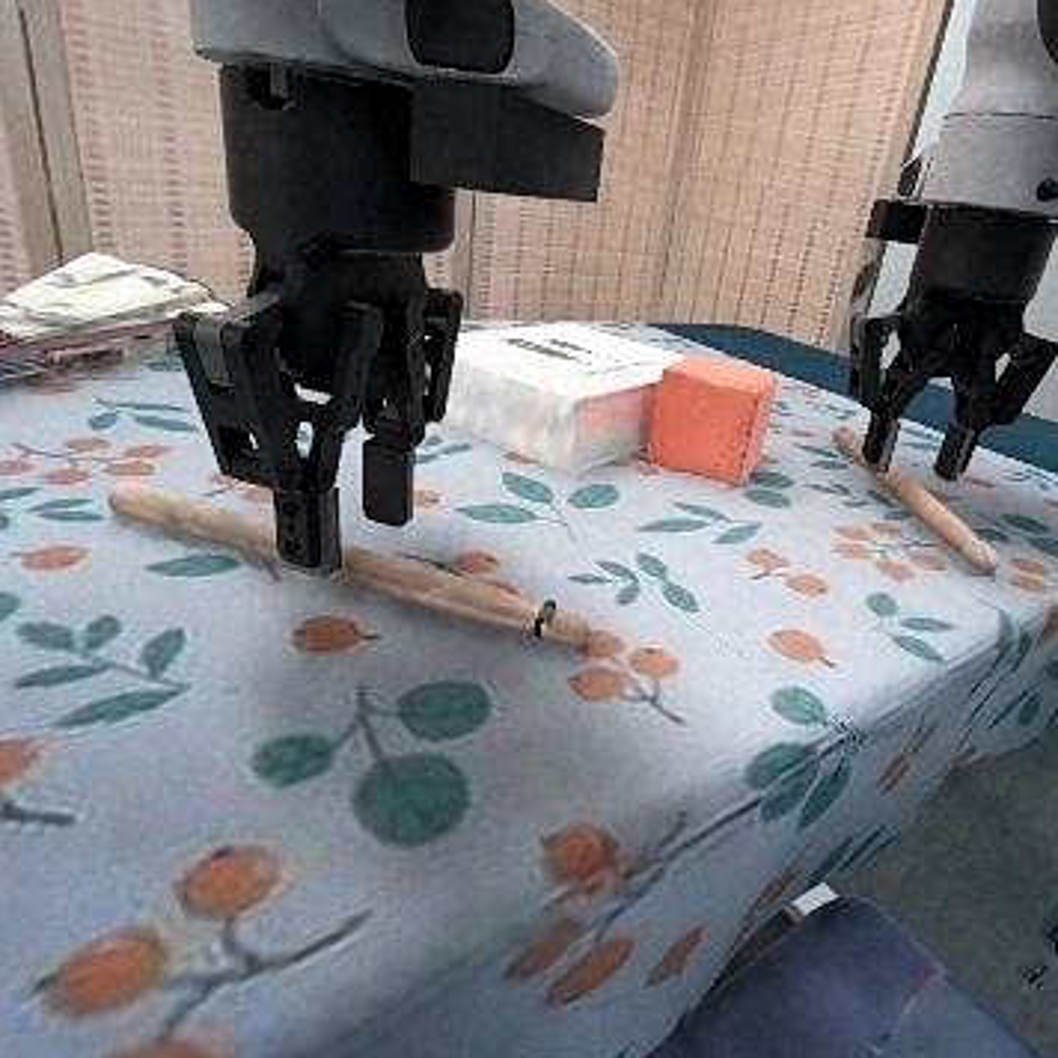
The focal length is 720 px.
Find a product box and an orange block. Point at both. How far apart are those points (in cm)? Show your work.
Product box: pixel (607, 432), depth ≈ 48.3 cm
Orange block: pixel (714, 444), depth ≈ 48.2 cm
Offset across the image ≈ 7.3 cm
Depth offset = 48.3 − 48.2 = 0.1 cm
Total distance = √(offset across the image² + depth offset²) = √(7.3² + 0.1²) = 7.3 cm
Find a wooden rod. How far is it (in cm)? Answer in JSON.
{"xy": [372, 575], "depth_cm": 30.0}
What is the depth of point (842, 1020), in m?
0.580
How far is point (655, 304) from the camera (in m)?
1.440
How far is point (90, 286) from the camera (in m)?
0.572
